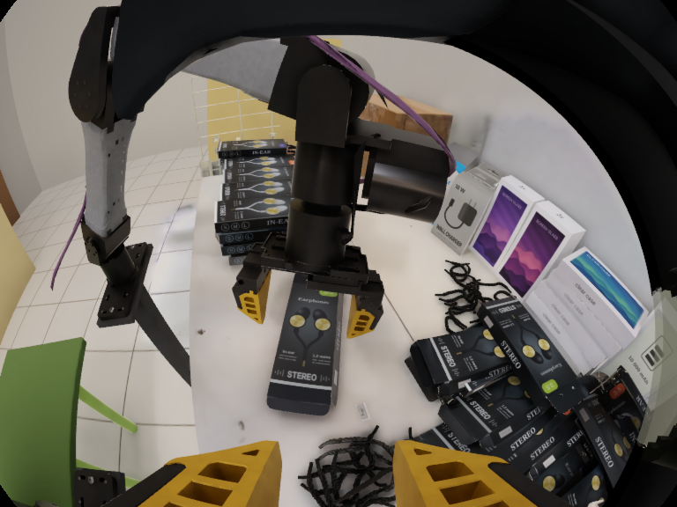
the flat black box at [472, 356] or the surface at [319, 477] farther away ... The flat black box at [472, 356].
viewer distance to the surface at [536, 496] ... 3.2 cm.
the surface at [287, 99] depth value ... 17.3 cm.
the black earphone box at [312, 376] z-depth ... 30.5 cm.
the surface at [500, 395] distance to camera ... 29.5 cm.
